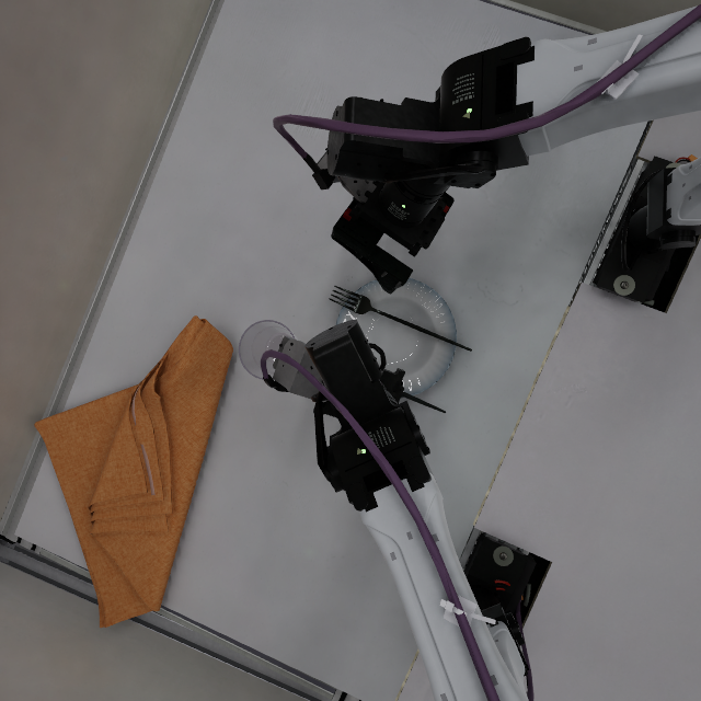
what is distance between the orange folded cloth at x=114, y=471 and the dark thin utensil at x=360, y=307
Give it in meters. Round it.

0.47 m.

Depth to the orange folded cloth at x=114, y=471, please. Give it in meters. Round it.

0.70 m.

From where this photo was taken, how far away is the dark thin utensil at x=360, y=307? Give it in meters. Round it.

0.67 m.

